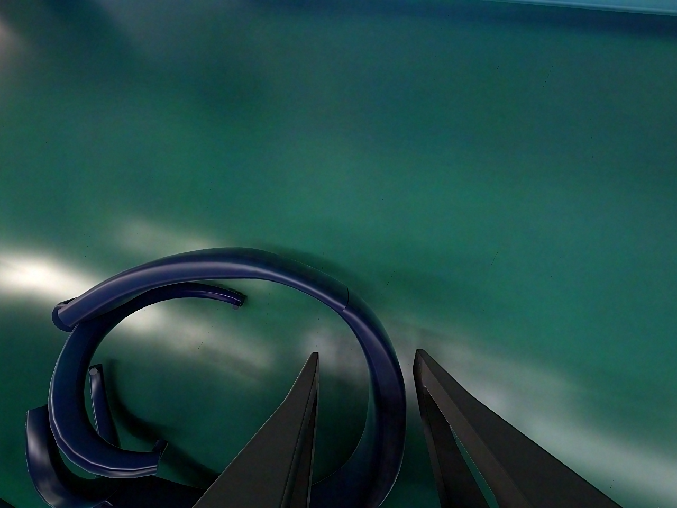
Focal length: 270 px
1. The point at (332, 203) is how far from the camera? (in cm) A rough figure will do. Answer in a sentence.
The range from the camera to the point at (332, 203) is 18 centimeters.
2. what depth is the point at (371, 53) at
(in cm) A rough figure will do. Answer in a sentence.
The range from the camera to the point at (371, 53) is 20 centimeters.
3. The point at (514, 214) to the point at (129, 144), how far? (in cm) A rough figure will do. Answer in a sentence.
The distance from the point at (514, 214) to the point at (129, 144) is 28 centimeters.
4. Which is the far one, the point at (116, 197) or the point at (514, 214)? Answer in a sentence.
Between the point at (514, 214) and the point at (116, 197), the one that lies farther from the camera is the point at (116, 197).
5. The point at (332, 203) to the point at (371, 53), how far? (in cm) A rough figure will do. Answer in a sentence.
A string stretched from the point at (332, 203) to the point at (371, 53) would measure 12 centimeters.
6. I want to know how far the point at (496, 371) is from the camera. (in cm) A rough figure will do. Answer in a sentence.
Looking through the camera, the point at (496, 371) is about 14 centimeters away.
